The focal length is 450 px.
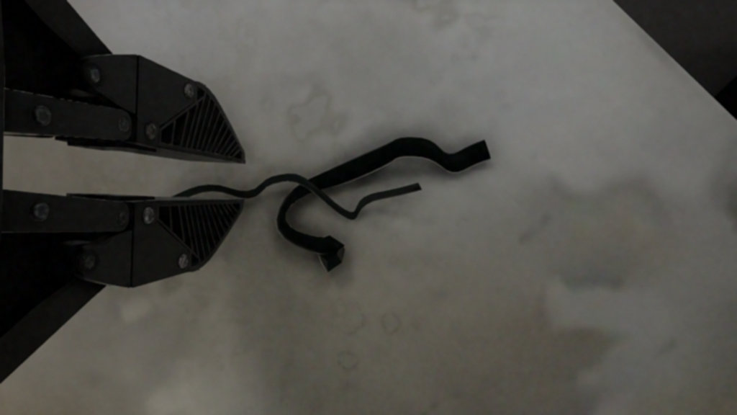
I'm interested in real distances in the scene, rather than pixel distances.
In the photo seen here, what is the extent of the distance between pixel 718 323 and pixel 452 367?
4.27 inches

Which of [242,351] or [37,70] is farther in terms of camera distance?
[242,351]

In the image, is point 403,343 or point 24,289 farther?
point 403,343

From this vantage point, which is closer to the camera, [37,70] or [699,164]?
[37,70]

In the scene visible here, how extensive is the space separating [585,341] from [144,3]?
0.255m

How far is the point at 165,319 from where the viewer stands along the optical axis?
0.222 m

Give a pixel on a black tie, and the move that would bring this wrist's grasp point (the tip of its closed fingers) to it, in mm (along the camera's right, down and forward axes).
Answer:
(194, 190), offset (-15, -2, 14)

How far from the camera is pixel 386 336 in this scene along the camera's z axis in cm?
20.5

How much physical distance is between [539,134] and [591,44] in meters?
0.042

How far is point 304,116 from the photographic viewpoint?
20.9 centimetres

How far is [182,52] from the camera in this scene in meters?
0.218

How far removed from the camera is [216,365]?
0.218 meters

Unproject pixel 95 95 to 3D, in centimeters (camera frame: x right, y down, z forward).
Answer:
(-6.7, -2.7, 11.2)

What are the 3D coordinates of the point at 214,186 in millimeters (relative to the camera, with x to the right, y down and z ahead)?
(-70, -10, 206)

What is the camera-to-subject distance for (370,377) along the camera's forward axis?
0.207 metres

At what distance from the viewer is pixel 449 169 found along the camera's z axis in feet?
0.637

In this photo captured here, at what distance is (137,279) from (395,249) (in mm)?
108

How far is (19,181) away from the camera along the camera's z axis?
23.3 centimetres
